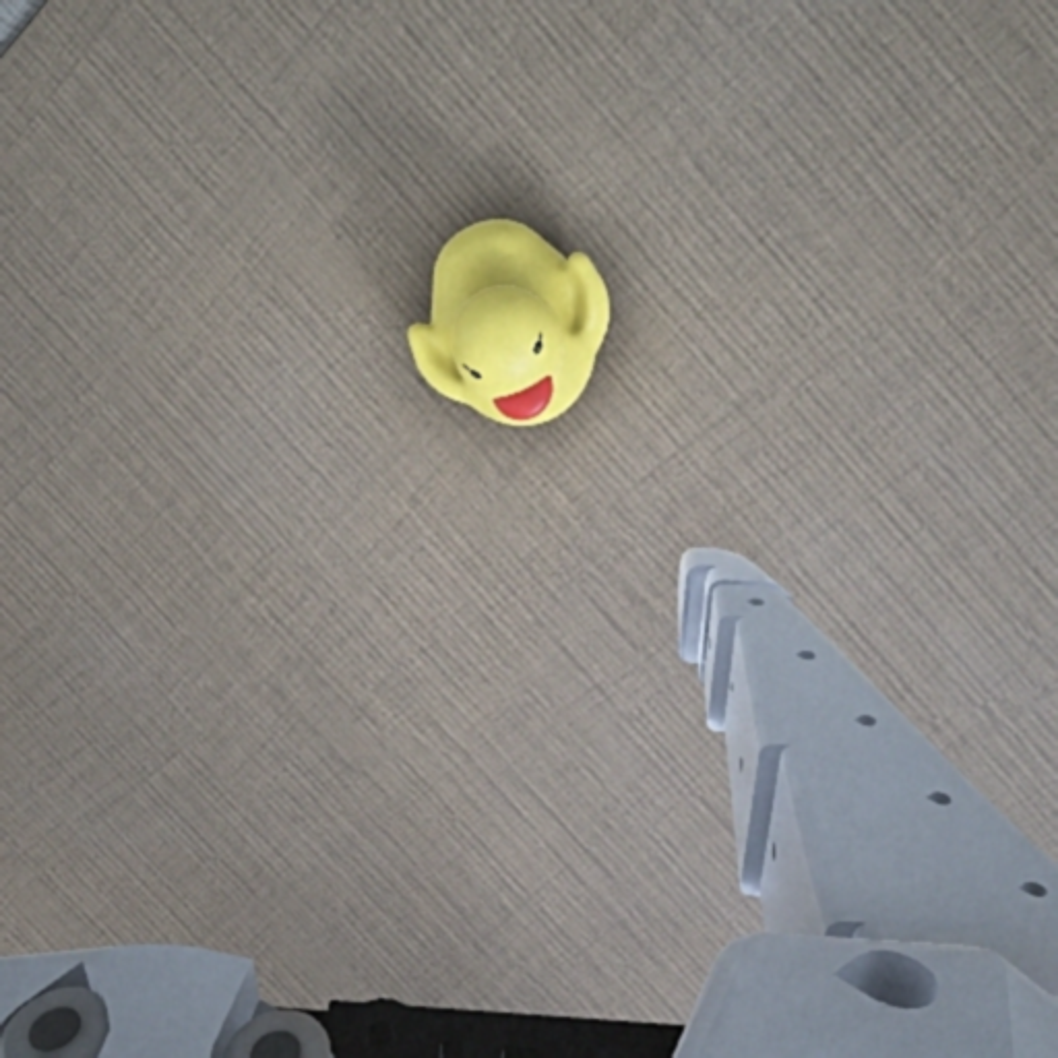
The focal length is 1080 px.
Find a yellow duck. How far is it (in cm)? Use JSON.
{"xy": [544, 310], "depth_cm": 16.8}
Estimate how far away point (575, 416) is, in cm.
19.3
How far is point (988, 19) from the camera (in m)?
0.17
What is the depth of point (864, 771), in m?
0.08
